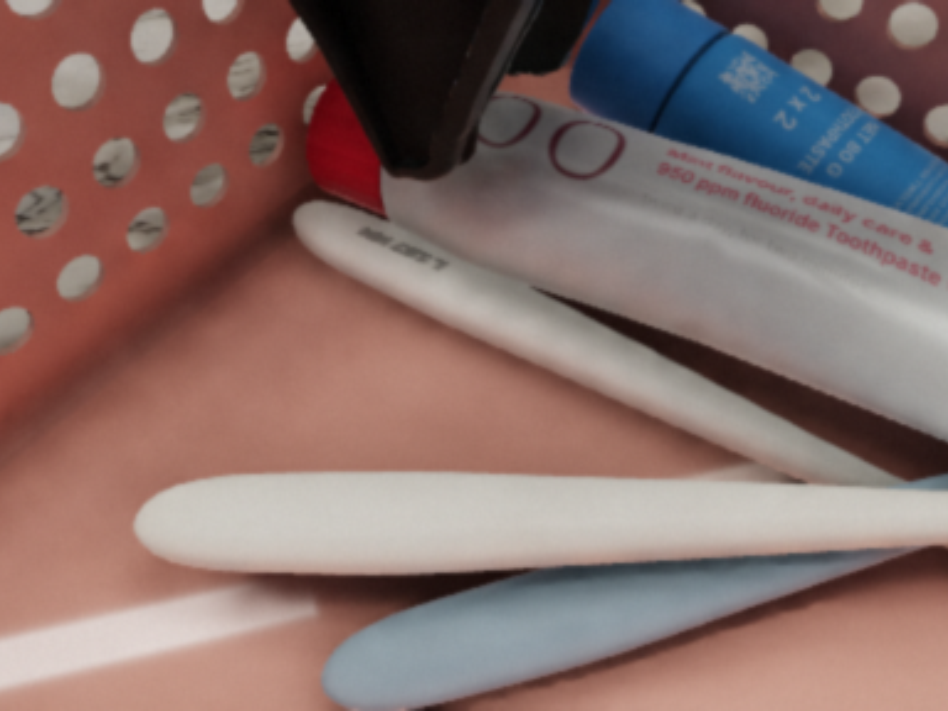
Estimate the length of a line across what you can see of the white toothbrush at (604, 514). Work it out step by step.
Actual size ≈ 1.2 cm
Endpoints: (604, 477), (604, 562)
Size in the image = 562 − 477 = 85 px
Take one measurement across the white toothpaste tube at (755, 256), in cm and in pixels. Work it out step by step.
Actual size ≈ 3.1 cm
Endpoints: (720, 350), (786, 175)
Size in the image = √((786 − 720)² + (350 − 175)²) = 187 px
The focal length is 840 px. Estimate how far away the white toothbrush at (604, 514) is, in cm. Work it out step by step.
Distance = focal length × actual size ÷ size in the image = 840 × 1.2 ÷ 85 = 11.9 cm
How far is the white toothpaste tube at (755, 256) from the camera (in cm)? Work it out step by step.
Distance = focal length × actual size ÷ size in the image = 840 × 3.1 ÷ 187 = 13.9 cm
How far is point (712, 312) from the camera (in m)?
0.137
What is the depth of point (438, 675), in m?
0.121
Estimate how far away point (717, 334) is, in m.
0.139
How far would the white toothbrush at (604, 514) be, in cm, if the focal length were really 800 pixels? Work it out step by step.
Distance = focal length × actual size ÷ size in the image = 800 × 1.2 ÷ 85 = 11.3 cm
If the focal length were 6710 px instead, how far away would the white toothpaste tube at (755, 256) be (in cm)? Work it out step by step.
Distance = focal length × actual size ÷ size in the image = 6710 × 3.1 ÷ 187 = 111.2 cm
